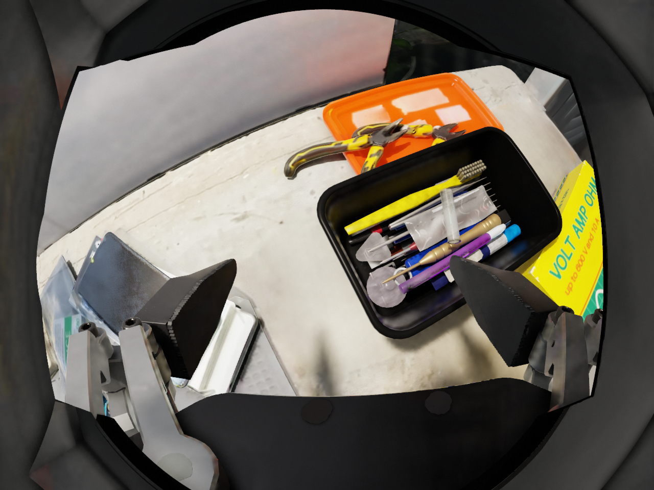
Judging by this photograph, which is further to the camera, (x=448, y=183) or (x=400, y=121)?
(x=400, y=121)

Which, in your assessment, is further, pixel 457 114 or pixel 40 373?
pixel 457 114

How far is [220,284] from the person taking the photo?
104mm

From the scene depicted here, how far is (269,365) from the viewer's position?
0.225 metres

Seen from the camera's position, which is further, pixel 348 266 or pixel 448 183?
pixel 448 183

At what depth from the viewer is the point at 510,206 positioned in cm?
24.9

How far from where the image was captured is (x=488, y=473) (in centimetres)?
1.1

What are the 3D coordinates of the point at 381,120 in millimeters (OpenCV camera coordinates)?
(59, -135, 296)

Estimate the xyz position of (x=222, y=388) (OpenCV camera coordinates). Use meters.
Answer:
(-0.085, 0.116, 0.208)

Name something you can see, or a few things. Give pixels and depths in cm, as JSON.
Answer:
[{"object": "yellow black pliers", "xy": [365, 142], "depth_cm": 26.0}, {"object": "yellow brush", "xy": [376, 217], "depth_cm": 23.9}]

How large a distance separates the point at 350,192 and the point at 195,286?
15.1 centimetres

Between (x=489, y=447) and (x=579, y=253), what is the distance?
0.275 meters

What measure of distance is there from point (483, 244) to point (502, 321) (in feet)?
0.538

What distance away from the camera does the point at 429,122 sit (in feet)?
0.974

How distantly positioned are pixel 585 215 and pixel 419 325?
0.222m

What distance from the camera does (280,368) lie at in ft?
0.737

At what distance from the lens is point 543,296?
7.3 centimetres

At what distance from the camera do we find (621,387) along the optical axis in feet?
0.032
